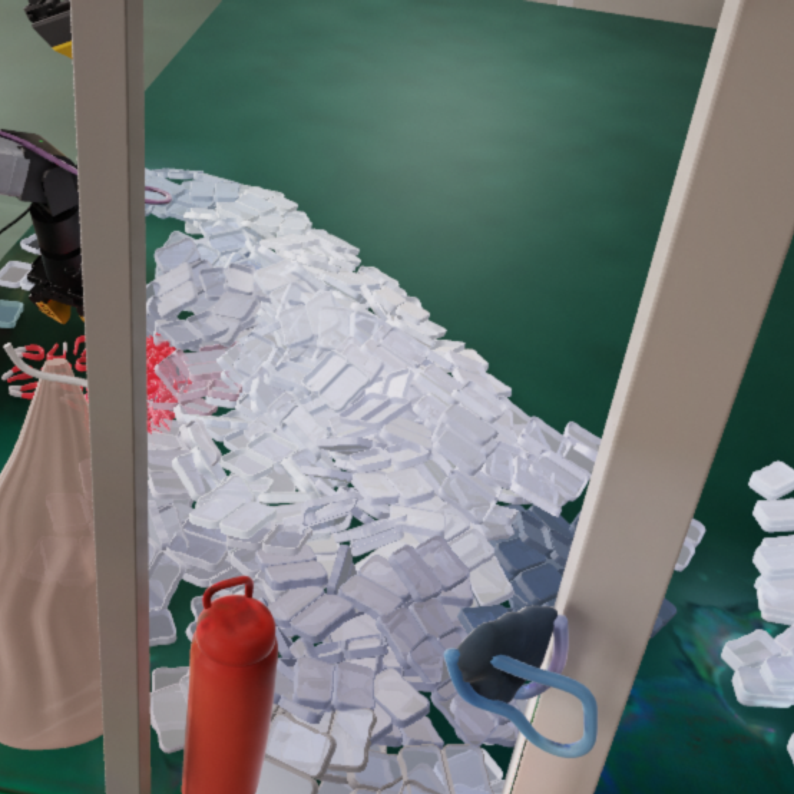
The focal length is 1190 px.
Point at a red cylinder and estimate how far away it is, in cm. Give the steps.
Location: (227, 672)
Endpoints: (187, 697), (273, 703)
Apparent size = sqrt((273 - 187)**2 + (703 - 697)**2) = 86 px
Real size ~ 6.7 cm
Distance = focal length * real size / apparent size = 1190 * 6.7 / 86 = 92.7 cm
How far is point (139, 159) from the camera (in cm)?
65.2
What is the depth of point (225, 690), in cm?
89.7
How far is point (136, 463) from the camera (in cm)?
76.2
